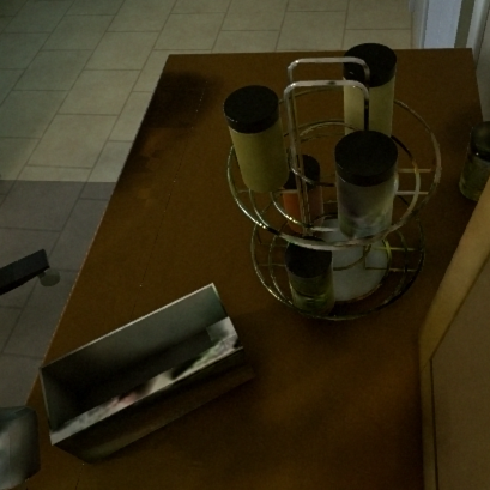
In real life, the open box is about 17.1 centimeters long.
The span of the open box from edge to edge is 9.8 centimeters.
